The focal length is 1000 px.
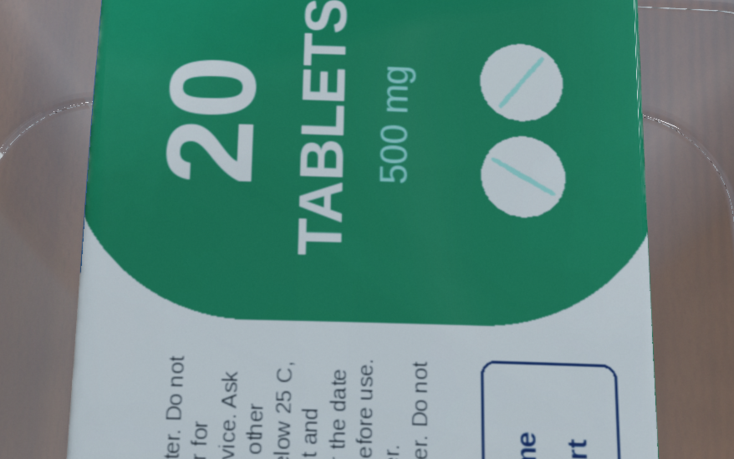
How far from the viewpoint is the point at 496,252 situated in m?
0.087

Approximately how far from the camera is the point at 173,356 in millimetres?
84

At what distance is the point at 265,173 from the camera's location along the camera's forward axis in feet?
0.290

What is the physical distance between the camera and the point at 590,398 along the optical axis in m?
0.083

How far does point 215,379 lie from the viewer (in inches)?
3.30

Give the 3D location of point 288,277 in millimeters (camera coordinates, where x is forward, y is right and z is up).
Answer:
(86, -7, -4)

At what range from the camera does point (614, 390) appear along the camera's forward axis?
0.084 metres

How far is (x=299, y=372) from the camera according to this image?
0.084 m

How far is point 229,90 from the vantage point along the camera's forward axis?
0.297ft

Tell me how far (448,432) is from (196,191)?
0.099 ft

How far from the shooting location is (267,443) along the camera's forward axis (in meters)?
0.083

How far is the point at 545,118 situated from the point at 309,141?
21mm

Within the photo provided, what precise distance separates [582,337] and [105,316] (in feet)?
0.134

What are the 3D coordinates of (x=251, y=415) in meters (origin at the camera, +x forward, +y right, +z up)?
(0.083, -0.010, -0.015)

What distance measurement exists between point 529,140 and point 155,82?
1.35 inches

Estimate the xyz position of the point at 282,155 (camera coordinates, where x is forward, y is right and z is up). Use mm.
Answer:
(89, -8, 7)

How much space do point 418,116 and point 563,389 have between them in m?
0.027
